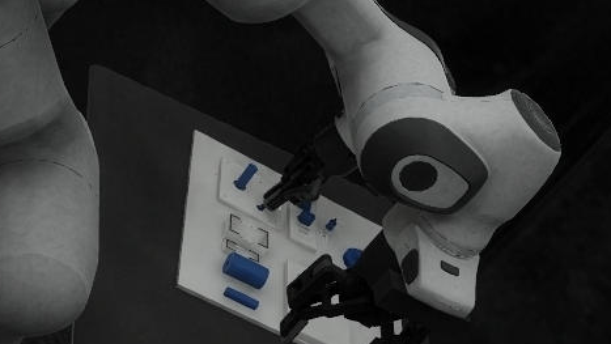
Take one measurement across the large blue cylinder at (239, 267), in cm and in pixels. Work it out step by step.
Actual size ~ 6.4 cm
Edges: (225, 260), (266, 281)
Apparent size = sqrt((266 - 225)**2 + (281 - 260)**2) = 46 px
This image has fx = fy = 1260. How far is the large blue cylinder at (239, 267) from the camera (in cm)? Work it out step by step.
Depth = focal length * actual size / apparent size = 1260 * 6.4 / 46 = 175.3 cm
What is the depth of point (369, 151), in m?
1.05
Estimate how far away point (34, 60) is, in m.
0.96
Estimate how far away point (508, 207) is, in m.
1.11
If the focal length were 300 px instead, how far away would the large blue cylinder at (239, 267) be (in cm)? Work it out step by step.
Depth = focal length * actual size / apparent size = 300 * 6.4 / 46 = 41.7 cm
